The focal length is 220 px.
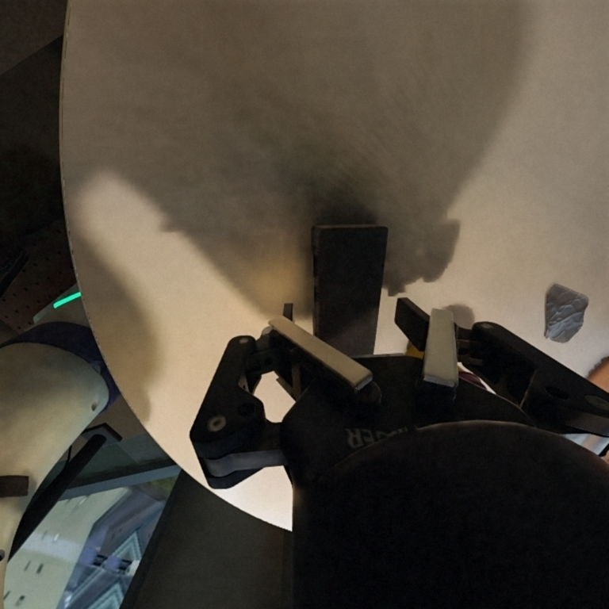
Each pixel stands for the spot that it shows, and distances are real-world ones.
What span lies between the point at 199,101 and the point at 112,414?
0.684 metres

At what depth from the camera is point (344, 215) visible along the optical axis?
16.2cm

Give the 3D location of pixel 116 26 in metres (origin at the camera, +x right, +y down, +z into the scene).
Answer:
(-0.103, -0.153, 0.119)

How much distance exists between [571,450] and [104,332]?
10.96 inches

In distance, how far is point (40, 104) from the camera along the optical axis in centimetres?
28.2

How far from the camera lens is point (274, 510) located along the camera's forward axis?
333 mm

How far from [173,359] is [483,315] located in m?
0.300

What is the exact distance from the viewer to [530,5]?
0.121 meters

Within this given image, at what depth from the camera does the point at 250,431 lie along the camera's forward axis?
0.070 metres

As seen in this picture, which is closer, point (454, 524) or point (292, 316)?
point (454, 524)

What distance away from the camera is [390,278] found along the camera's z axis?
18.4 centimetres

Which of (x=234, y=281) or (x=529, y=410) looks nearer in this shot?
(x=529, y=410)

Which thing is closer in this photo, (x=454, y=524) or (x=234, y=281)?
(x=454, y=524)

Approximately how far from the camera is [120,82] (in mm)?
128

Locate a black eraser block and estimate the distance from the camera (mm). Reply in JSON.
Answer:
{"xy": [359, 292], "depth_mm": 158}

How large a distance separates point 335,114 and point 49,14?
160.6 centimetres

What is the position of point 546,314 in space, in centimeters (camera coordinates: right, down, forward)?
(22.6, 0.9, 20.1)

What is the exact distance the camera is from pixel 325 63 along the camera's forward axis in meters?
0.127
